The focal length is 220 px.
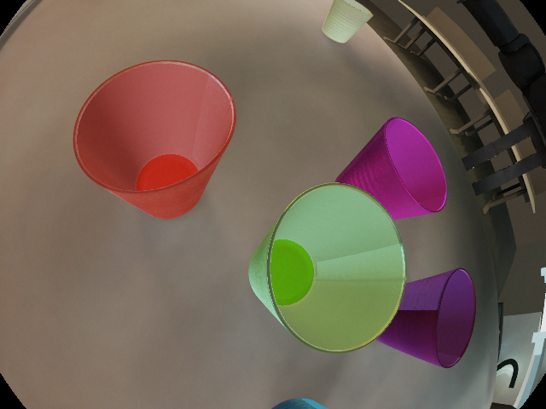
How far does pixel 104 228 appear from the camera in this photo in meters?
0.127

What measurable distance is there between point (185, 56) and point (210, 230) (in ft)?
0.652

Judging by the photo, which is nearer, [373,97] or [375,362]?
[375,362]

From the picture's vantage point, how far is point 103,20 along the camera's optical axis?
17.9cm

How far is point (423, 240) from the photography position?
22.7 cm

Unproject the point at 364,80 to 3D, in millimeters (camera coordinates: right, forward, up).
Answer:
(148, 296, 200)

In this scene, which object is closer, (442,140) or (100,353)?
(100,353)

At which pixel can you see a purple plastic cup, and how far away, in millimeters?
[427, 313], 104 millimeters

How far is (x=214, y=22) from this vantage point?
0.235m

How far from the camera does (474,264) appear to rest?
0.268 metres

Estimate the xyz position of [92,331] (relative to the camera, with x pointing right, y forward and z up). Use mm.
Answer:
(-128, 100, -90)

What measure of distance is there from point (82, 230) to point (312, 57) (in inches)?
13.42

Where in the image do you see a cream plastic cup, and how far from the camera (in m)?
(352, 14), 0.249 m

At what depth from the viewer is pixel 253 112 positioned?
0.654ft

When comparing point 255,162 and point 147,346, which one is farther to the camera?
point 255,162

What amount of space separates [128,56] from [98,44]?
6.9 centimetres

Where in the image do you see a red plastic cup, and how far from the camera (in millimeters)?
[156,145], 142 millimeters

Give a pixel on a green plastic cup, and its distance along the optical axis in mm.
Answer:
[330,236], 141 mm

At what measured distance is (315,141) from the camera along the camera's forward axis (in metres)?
0.213

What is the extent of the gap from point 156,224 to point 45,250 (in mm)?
102

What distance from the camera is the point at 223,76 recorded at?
20.3 cm
